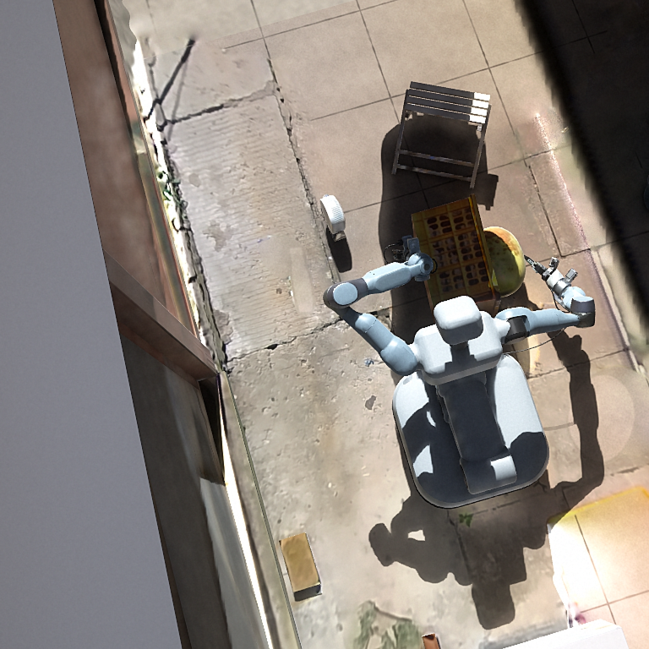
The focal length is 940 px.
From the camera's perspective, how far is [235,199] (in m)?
4.45

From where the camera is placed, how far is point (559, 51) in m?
4.54

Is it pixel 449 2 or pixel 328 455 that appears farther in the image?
pixel 449 2

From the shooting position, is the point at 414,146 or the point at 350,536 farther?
the point at 414,146

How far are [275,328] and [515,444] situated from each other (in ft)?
3.92

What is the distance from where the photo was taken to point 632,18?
4547mm

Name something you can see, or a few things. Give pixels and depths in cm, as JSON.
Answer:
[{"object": "slatted seat", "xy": [411, 101], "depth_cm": 421.4}, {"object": "small white appliance", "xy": [335, 208], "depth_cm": 419.2}, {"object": "tan brick", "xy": [299, 569], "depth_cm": 405.4}]

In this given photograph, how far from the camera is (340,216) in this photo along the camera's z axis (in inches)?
165.22

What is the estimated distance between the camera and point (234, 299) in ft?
14.22

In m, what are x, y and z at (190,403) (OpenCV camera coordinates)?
(-0.552, 0.325, 3.862)

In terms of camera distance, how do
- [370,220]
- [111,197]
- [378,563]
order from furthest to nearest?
1. [370,220]
2. [378,563]
3. [111,197]

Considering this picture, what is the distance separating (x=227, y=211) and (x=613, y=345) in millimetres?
1876

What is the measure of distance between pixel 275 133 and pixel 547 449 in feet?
6.41

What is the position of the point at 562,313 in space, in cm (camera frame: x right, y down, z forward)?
(90.9, -4.0, 358.1)

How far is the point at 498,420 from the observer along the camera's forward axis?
390.1 centimetres

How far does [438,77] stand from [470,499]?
2.04m

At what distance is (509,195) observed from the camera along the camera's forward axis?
4395 millimetres

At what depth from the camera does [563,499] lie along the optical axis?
405.7 centimetres
